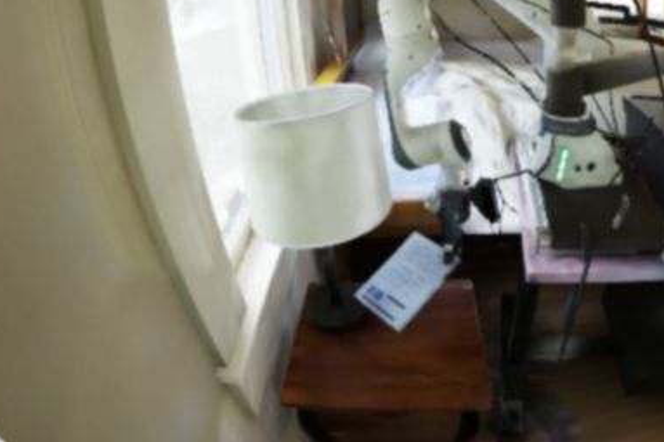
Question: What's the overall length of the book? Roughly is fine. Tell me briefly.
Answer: The actual length of the book is close to 20 cm.

